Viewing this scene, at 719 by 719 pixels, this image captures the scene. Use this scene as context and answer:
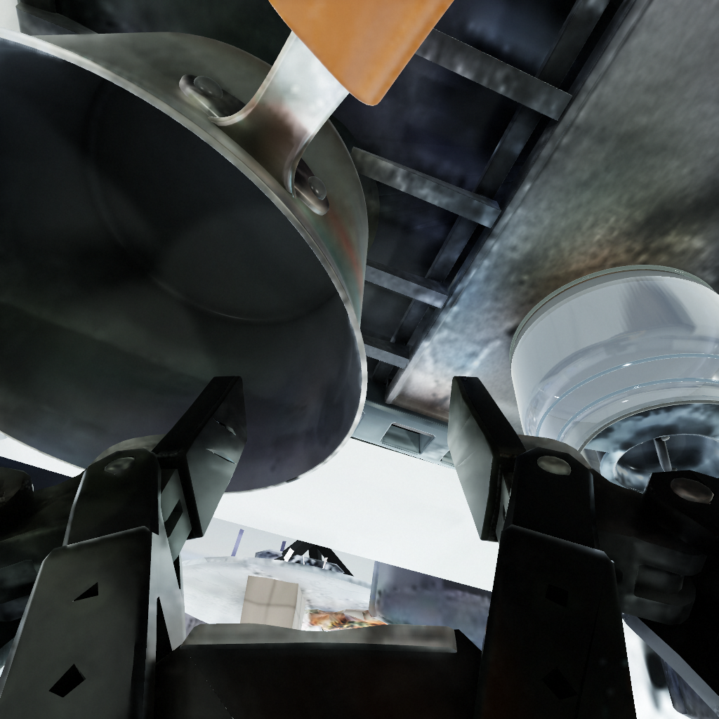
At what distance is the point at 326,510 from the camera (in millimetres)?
560

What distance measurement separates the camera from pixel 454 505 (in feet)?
1.665

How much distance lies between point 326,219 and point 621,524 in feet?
0.372

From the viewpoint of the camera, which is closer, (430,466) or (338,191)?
(338,191)

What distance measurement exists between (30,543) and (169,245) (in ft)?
0.767

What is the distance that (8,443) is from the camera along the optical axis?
548 mm

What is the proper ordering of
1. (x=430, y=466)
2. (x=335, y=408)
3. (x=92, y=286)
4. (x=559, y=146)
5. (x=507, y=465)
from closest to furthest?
(x=507, y=465) < (x=335, y=408) < (x=559, y=146) < (x=92, y=286) < (x=430, y=466)

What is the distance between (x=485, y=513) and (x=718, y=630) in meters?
0.038

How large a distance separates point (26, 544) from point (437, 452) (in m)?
0.340

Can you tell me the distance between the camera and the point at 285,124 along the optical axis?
0.314 ft

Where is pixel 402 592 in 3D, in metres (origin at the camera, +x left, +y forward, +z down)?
(-0.085, 0.813, 0.461)

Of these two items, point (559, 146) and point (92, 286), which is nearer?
point (559, 146)

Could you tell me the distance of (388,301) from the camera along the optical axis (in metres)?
0.334

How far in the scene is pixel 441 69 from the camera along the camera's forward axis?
22.6cm

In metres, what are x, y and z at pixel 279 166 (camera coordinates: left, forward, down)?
(0.021, 0.109, -0.051)

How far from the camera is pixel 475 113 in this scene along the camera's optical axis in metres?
0.238

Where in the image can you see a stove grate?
(563, 55)

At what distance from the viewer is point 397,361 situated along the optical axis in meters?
0.310
